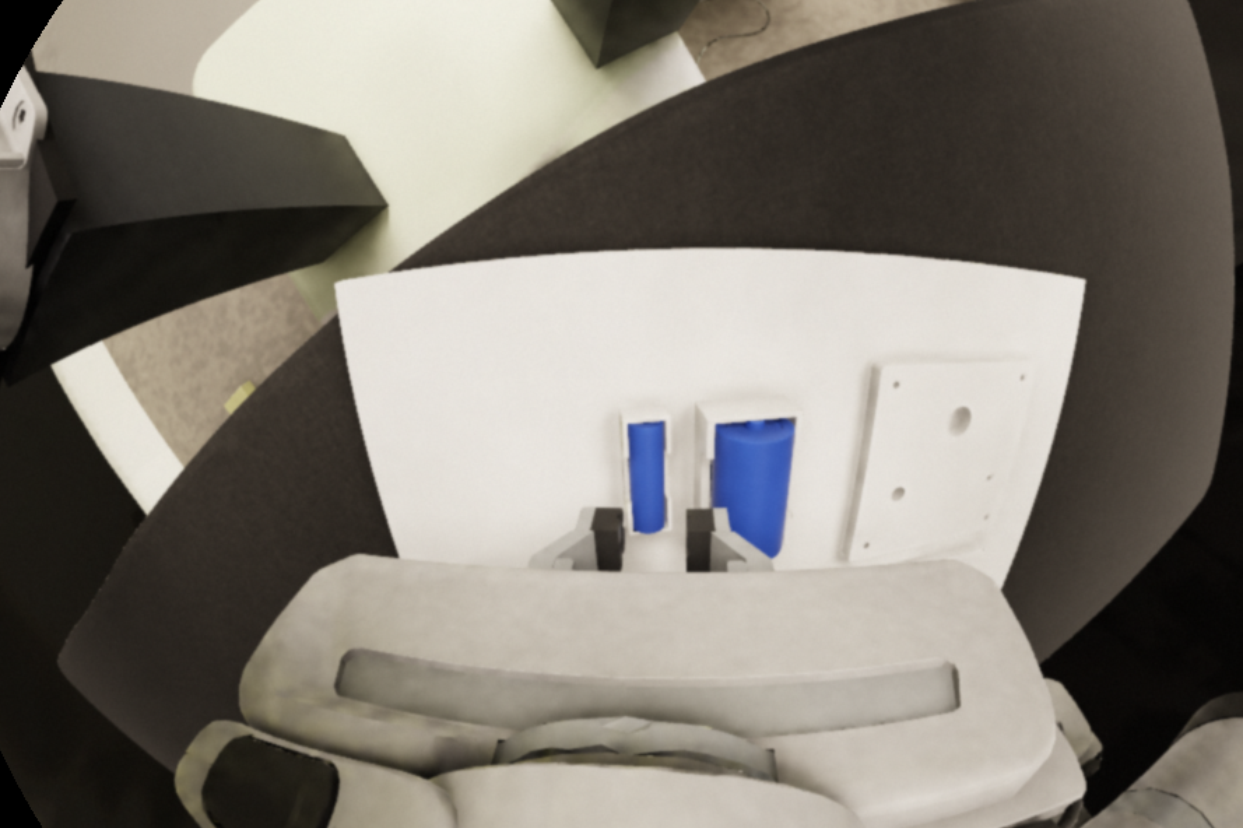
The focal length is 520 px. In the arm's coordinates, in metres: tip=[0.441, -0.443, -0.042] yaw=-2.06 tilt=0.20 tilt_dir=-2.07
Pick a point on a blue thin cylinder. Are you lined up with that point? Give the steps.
Blue thin cylinder: at (652, 460)
Spot straight below the gripper: (645, 490)
Gap right in the picture: about 0.003 m
Gap up in the picture: about 0.014 m
Picture right, in the arm's axes = (cos(yaw), sin(yaw)) = (cos(-2.06), sin(-2.06)) = (-0.470, -0.883)
Picture up, in the arm's axes = (-sin(yaw), cos(yaw)) = (0.883, -0.470)
Move = gap right * picture right + gap up * picture up = 0.003 * (-0.470, -0.883) + 0.014 * (0.883, -0.470) = (0.011, -0.009) m
New position = tip + move = (0.441, -0.443) + (0.011, -0.009) = (0.452, -0.452) m
Length of the move = sqrt(0.011^2 + (-0.009)^2) = 0.014 m
Lined up (within 0.02 m)? 0.014 < 0.02, so yes
